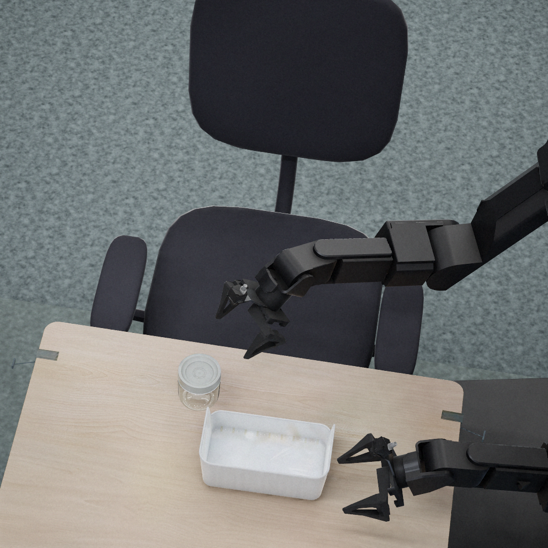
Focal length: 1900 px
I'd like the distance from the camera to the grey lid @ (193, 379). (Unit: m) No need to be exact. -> About 3.5 meters from the camera.
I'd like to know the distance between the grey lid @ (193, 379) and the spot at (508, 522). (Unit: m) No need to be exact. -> Somewhere around 0.8 meters.
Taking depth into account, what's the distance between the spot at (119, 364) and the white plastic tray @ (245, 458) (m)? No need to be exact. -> About 0.3 meters apart.
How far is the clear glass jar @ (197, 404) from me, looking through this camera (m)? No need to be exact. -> The depth is 3.5 meters.
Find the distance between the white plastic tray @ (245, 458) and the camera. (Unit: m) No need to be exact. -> 3.5 meters from the camera.
